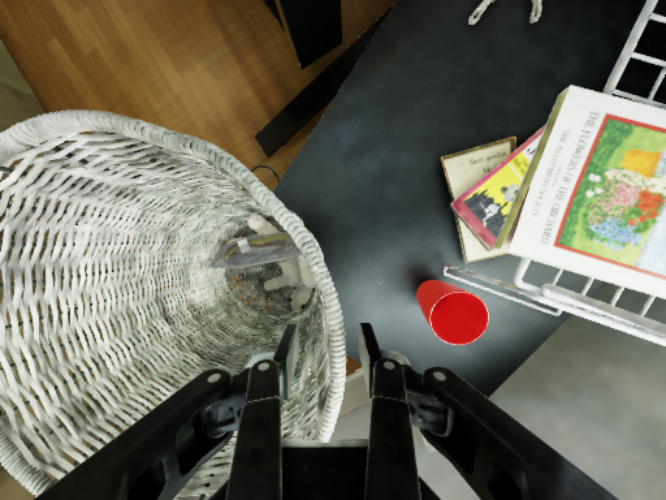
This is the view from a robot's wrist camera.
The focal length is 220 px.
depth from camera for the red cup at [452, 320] 34.6 cm
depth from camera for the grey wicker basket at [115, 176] 15.8 cm
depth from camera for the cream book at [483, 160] 34.3 cm
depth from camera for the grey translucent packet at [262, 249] 32.4 cm
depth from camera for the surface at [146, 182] 18.5 cm
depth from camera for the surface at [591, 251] 17.4 cm
